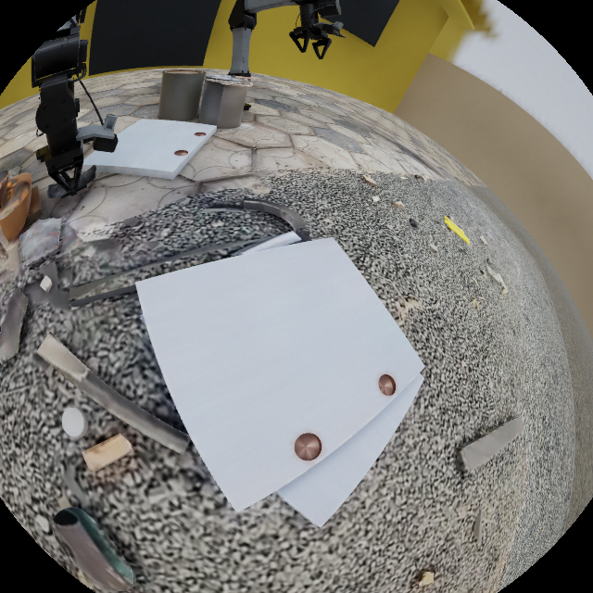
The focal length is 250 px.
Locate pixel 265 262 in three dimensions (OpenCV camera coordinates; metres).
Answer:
(-0.040, -0.044, 0.316)

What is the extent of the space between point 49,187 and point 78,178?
77 millimetres

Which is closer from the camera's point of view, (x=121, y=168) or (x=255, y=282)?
(x=255, y=282)

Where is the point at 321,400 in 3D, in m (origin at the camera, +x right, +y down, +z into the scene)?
(0.026, 0.108, 0.239)

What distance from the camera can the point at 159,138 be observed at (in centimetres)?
45.9

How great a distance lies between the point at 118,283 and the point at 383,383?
35.3cm

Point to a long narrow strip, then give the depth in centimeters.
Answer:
[139, 420], 17.9 centimeters

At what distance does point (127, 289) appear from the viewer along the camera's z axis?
0.837ft

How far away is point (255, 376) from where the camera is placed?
23.0 cm

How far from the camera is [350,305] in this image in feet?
1.077

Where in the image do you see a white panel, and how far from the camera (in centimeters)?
(312, 355), 26.6 centimeters

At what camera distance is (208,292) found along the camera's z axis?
0.263 meters

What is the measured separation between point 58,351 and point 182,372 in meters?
0.156

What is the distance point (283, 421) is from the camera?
0.214 meters

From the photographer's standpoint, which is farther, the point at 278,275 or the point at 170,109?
the point at 170,109

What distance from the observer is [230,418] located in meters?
0.199

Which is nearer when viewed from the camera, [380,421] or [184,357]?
[184,357]

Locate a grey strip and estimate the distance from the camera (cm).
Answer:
(501, 435), 30.6 cm

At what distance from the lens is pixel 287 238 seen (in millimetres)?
368

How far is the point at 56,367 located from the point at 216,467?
0.652 feet
